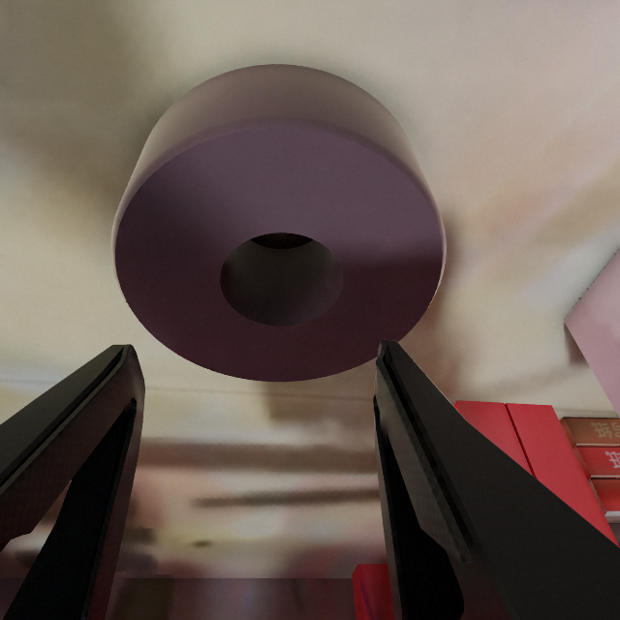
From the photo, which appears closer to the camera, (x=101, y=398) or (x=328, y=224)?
(x=101, y=398)

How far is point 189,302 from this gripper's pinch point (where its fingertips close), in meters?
0.06

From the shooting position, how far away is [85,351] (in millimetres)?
247

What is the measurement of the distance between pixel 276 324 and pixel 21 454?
0.11m

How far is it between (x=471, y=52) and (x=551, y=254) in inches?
3.92

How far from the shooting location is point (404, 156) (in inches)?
5.49

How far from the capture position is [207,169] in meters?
0.13

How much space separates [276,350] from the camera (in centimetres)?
18.4

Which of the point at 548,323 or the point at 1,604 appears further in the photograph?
the point at 1,604

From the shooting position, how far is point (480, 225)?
205 mm

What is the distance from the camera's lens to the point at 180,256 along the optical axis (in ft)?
0.50

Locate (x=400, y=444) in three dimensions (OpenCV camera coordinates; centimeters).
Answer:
(1.4, 2.1, 7.6)

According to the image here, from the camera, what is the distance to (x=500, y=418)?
0.941ft

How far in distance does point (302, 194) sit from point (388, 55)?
0.06m

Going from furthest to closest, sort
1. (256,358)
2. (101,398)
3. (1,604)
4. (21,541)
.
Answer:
1. (1,604)
2. (21,541)
3. (256,358)
4. (101,398)

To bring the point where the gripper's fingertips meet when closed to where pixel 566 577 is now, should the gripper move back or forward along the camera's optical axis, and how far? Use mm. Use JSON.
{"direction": "back", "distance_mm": 62}

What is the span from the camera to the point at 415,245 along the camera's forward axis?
0.502 ft

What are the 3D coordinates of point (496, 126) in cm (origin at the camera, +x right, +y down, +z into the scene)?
(6.6, -6.5, 17.6)

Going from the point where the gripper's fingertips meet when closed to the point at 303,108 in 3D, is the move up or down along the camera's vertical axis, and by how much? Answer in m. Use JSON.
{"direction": "up", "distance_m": 0.067}

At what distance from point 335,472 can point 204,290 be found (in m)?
0.23

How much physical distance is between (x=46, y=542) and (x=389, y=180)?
0.12m

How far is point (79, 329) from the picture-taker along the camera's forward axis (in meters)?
0.24

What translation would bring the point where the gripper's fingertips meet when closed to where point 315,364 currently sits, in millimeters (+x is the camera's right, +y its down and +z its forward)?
(13, 7, 80)

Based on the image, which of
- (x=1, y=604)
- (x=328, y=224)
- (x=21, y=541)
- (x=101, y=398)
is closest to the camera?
(x=101, y=398)

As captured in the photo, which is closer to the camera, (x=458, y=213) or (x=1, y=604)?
(x=458, y=213)

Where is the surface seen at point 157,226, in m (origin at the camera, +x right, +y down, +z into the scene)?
(-0.044, -0.024, 0.144)

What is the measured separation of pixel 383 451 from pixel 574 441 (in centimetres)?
25.0
